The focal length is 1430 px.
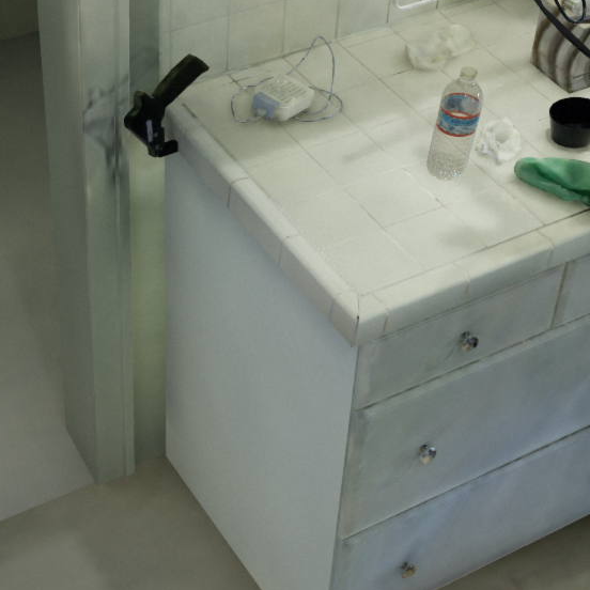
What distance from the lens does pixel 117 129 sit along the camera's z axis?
2.36 m

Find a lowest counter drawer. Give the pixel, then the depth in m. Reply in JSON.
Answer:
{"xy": [366, 585], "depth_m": 2.474}

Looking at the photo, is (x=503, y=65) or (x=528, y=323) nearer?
(x=528, y=323)

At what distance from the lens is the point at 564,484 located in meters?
2.65

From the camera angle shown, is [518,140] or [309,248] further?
[518,140]

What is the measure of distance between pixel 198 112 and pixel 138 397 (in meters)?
0.72

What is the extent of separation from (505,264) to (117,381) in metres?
0.95

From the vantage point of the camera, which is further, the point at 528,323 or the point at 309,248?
the point at 528,323

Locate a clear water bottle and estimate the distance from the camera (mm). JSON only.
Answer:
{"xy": [445, 145], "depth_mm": 2180}

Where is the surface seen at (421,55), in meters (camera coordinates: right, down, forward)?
(0.218, -0.413, 2.464)

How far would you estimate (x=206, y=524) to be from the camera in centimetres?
286.0

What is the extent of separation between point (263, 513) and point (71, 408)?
546 mm

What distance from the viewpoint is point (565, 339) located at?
91.80 inches

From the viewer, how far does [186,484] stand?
2930 mm

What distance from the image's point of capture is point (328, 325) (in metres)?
2.13

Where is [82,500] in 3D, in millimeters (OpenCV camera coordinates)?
(-430, 417, 2886)

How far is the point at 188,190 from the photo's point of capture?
2.42m

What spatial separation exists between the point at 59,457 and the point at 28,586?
328 mm

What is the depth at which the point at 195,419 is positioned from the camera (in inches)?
108.67
